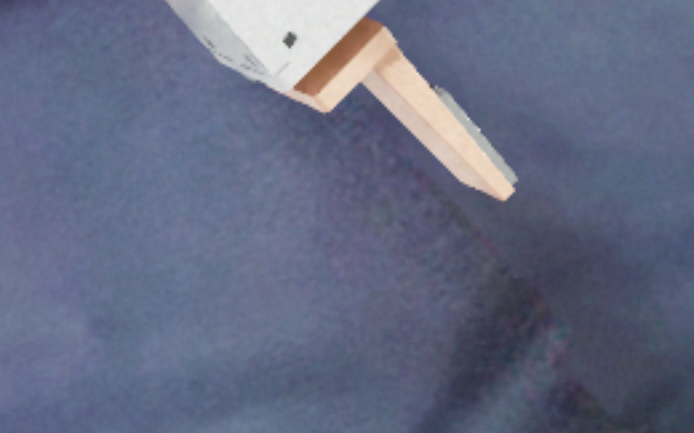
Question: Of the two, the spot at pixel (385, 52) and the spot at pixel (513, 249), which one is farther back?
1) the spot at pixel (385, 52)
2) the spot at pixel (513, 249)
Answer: 2)

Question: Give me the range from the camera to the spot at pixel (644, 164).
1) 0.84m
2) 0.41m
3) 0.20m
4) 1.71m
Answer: 4)

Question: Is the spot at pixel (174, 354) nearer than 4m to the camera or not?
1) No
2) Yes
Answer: 2)

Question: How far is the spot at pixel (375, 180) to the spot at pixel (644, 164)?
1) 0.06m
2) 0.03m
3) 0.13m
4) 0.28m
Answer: 3)

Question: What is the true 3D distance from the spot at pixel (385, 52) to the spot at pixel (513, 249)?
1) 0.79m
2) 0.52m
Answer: 1)

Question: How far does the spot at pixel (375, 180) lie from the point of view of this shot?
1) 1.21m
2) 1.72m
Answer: 2)

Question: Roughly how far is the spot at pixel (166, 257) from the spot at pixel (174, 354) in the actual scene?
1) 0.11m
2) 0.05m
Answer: 2)

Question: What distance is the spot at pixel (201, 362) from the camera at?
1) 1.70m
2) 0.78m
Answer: 1)

